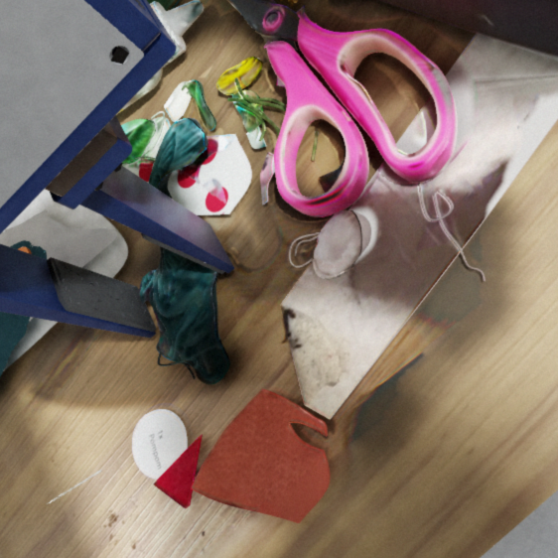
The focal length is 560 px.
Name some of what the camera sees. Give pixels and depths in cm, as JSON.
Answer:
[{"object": "small yellow oval scrap", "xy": [253, 63], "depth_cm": 25.9}, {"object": "pink scissors", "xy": [300, 112], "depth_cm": 23.3}, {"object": "orange-red felt scrap", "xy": [265, 451], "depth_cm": 21.3}, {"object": "white oval paper tag", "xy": [158, 448], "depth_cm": 23.7}]

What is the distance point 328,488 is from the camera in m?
0.20

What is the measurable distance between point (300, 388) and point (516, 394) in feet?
0.25

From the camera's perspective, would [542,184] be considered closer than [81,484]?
Yes

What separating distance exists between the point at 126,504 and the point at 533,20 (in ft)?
0.80

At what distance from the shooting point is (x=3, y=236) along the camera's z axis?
0.31m

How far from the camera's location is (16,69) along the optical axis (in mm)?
119

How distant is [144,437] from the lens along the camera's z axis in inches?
9.51

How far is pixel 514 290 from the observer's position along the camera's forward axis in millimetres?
188

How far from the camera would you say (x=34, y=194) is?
0.477 feet

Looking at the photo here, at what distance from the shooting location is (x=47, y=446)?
27.0 centimetres

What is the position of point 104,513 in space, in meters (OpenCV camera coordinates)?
(-0.079, 0.107, 0.244)

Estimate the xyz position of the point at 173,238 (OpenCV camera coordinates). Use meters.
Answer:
(-0.038, -0.014, 0.201)

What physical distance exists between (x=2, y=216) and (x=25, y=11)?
0.06 metres

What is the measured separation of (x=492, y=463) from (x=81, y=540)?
185mm

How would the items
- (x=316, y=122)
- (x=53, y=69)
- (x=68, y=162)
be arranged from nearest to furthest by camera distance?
(x=53, y=69) → (x=68, y=162) → (x=316, y=122)

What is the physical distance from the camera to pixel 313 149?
0.24m

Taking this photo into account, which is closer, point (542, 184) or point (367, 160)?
point (542, 184)
